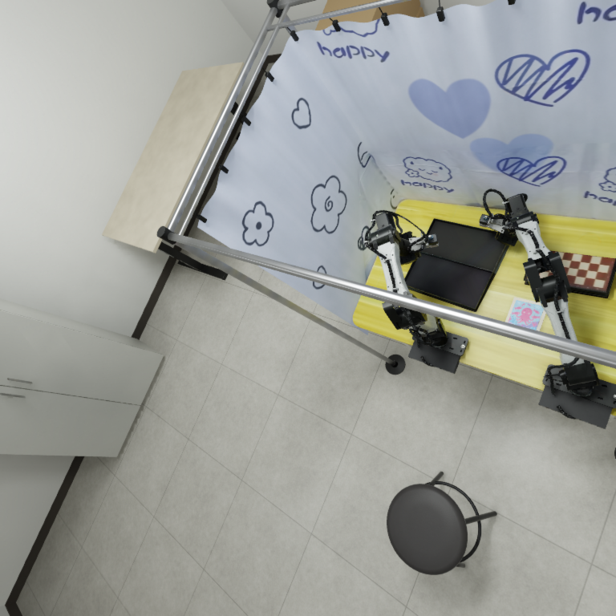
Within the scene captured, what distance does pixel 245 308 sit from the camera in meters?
3.19

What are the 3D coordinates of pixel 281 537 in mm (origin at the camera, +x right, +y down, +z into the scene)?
(-154, 1358, 2440)

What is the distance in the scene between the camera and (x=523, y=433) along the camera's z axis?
196.3cm

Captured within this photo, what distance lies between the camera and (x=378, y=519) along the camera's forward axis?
2.19 meters

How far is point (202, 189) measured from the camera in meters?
1.05

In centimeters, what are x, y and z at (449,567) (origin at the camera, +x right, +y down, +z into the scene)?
(53.5, 98.0, 155.9)

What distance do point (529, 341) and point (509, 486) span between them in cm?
171.8

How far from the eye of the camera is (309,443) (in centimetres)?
253.7

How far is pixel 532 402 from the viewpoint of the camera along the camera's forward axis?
1.98m

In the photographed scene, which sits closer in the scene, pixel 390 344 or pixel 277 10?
pixel 277 10

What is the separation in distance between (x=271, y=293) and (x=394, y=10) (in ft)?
6.95

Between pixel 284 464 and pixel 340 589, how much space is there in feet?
2.38

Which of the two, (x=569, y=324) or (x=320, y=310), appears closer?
(x=569, y=324)

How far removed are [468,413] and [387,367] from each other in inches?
19.67

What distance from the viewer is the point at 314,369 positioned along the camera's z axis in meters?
2.68

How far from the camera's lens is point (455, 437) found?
2114mm

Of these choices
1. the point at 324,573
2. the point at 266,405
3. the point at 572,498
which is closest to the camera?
the point at 572,498

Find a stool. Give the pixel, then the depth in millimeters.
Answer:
[419,520], 1657 millimeters
